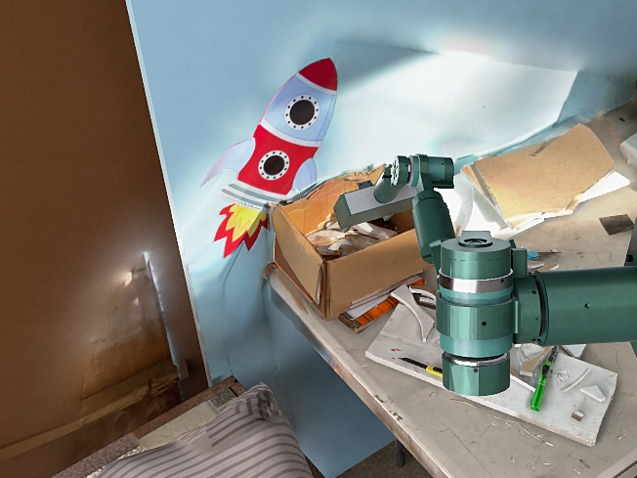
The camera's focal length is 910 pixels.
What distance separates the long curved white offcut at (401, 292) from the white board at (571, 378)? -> It's about 1.2 ft.
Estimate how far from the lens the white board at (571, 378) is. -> That's 5.4 ft.
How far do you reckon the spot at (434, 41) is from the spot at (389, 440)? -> About 3.7 ft, straight-line.
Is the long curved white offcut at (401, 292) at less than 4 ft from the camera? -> no
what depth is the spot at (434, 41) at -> Around 6.2 ft.
